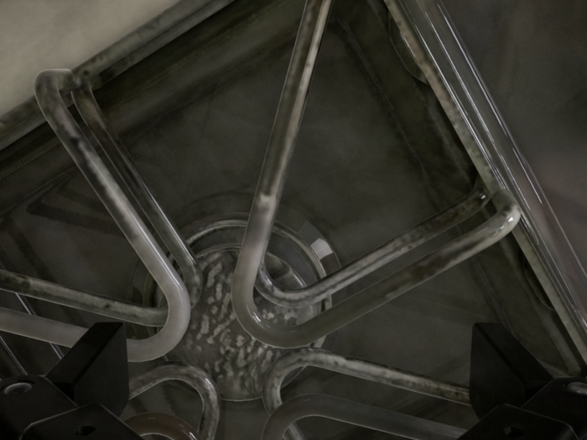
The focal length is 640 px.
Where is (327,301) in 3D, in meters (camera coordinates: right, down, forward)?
(0.015, 0.035, 0.279)

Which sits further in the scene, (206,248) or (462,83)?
(206,248)

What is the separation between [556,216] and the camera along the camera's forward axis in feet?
0.91

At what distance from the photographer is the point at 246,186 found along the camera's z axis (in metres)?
0.28

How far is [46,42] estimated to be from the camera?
0.25m

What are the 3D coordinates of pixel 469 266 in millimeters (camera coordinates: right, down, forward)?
(78, 20, 283)

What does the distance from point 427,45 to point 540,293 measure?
11.4 cm

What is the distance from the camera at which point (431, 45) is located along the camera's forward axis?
0.25 meters

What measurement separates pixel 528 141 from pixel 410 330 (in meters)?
0.10

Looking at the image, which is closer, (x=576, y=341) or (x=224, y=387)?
(x=576, y=341)

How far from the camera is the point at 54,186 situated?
0.910 ft

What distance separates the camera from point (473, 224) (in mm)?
268

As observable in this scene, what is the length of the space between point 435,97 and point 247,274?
0.365 feet

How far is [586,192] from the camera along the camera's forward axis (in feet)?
0.91

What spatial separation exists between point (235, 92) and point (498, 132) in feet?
0.36

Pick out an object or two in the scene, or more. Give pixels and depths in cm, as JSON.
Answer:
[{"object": "grate", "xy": [484, 232], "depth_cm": 18.9}]

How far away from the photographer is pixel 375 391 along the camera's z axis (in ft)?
0.96

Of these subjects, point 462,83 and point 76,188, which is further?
point 76,188
